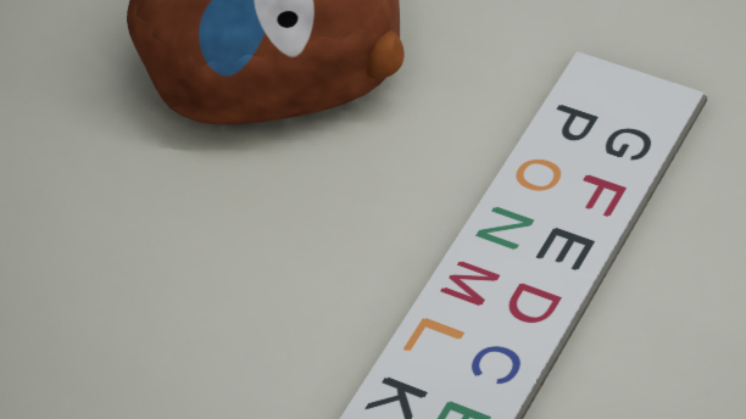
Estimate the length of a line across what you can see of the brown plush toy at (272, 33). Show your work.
Physical span ≈ 9.6 cm
Edges: (129, 33), (399, 33)
Span in pixels = 399 - 129 = 270 px
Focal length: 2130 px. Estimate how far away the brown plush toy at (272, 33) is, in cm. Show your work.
Depth = focal length × physical span / span in pixels = 2130 × 9.6 / 270 = 75.7 cm
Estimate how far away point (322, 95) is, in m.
0.755
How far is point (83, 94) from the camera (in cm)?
78.6
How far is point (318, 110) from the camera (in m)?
0.762
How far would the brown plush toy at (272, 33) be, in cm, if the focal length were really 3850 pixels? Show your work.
Depth = focal length × physical span / span in pixels = 3850 × 9.6 / 270 = 136.9 cm
